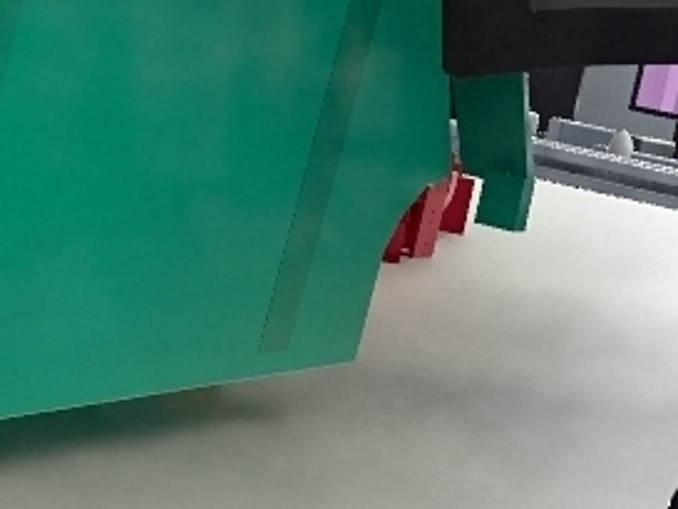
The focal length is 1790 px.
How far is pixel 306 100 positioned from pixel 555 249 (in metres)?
0.409

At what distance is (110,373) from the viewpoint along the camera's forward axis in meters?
0.219

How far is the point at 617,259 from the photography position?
0.659 meters

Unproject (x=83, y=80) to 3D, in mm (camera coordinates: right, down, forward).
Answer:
(-28, -19, 194)

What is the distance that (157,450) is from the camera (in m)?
0.236

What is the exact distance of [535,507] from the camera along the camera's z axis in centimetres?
25.4

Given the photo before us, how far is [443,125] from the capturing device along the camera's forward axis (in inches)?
11.48

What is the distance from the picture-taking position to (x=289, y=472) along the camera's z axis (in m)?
0.241

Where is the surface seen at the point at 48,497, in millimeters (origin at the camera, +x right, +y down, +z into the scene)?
(-33, 28, 204)

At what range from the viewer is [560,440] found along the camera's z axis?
0.305 metres

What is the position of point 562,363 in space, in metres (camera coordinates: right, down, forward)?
(0.047, 0.023, 0.388)

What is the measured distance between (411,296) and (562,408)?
108 mm

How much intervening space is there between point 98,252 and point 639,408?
6.77 inches

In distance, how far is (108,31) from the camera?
0.641ft

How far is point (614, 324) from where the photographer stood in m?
0.474
